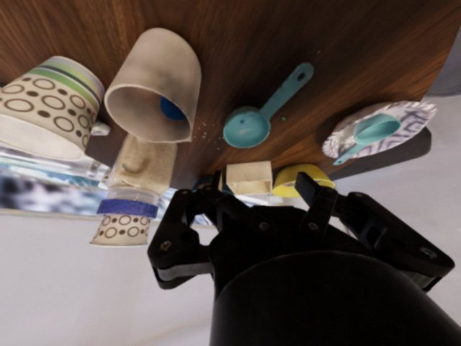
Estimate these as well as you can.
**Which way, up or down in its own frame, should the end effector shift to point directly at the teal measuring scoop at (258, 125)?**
up

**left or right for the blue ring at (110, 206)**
left

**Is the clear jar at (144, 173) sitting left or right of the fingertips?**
left

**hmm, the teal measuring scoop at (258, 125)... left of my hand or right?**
right

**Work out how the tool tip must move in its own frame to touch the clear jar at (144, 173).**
left by 7.7 inches, down by 1.5 inches, forward by 3.1 inches

